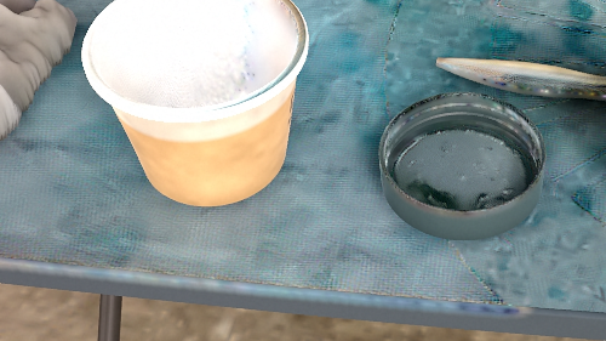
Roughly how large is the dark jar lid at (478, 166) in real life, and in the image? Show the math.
Actual size ≈ 8.8 cm
Edge pixels: (380, 166), (545, 166)
Apparent size = 545 - 380 = 165 px
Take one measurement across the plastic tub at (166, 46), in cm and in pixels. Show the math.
Actual size ≈ 10.9 cm
Edge pixels: (126, 132), (305, 23)
Apparent size = √((305 - 126)² + (132 - 23)²) = 210 px
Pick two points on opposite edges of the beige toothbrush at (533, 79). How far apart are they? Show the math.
Actual size ≈ 2.0 cm
Edge pixels: (532, 95), (536, 63)
Apparent size = √((536 - 532)² + (95 - 63)²) = 32 px
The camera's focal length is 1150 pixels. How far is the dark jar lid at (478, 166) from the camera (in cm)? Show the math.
Distance = focal length × actual size / apparent size = 1150 × 8.8 / 165 = 61.3 cm
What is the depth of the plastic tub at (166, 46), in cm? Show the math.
Distance = focal length × actual size / apparent size = 1150 × 10.9 / 210 = 59.7 cm
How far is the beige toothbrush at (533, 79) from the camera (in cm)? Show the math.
Distance = focal length × actual size / apparent size = 1150 × 2.0 / 32 = 71.9 cm
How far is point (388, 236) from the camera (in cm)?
61.3
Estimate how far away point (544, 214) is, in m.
0.62
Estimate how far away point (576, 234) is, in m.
0.61
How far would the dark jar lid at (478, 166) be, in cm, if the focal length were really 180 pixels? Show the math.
Distance = focal length × actual size / apparent size = 180 × 8.8 / 165 = 9.6 cm
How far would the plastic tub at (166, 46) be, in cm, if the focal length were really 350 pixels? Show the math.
Distance = focal length × actual size / apparent size = 350 × 10.9 / 210 = 18.2 cm
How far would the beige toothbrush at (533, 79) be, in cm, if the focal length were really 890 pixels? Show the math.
Distance = focal length × actual size / apparent size = 890 × 2.0 / 32 = 55.6 cm
